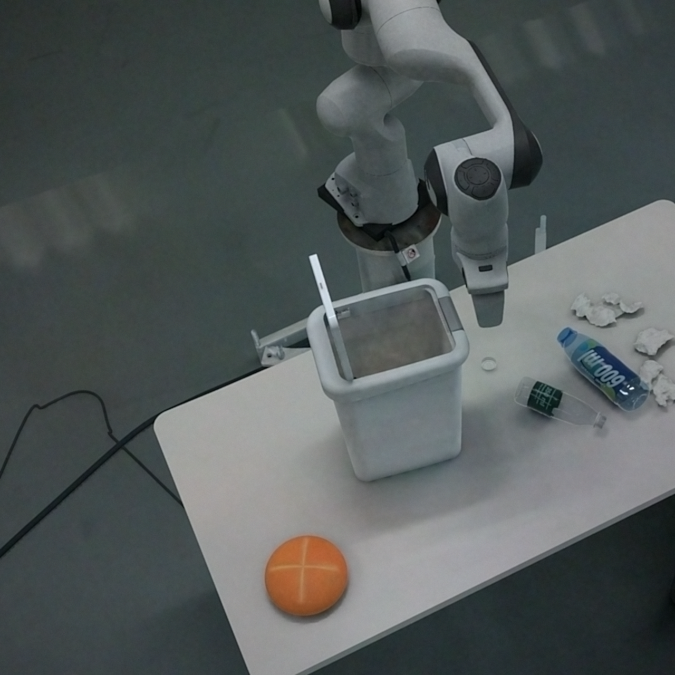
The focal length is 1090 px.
I'm wondering how far the storage bin at <384, 337> is from the clear plastic bottle at <560, 409>. Give it in feet. Digits only.
=> 1.2
Check whether the distance from the camera to the white crumpled tissue at <643, 341> exceeds 4 feet. Yes or no?
=> yes
how far away is the spot at <606, 581> from the camera in this shot
Give it in feet. Digits only.
=> 8.8
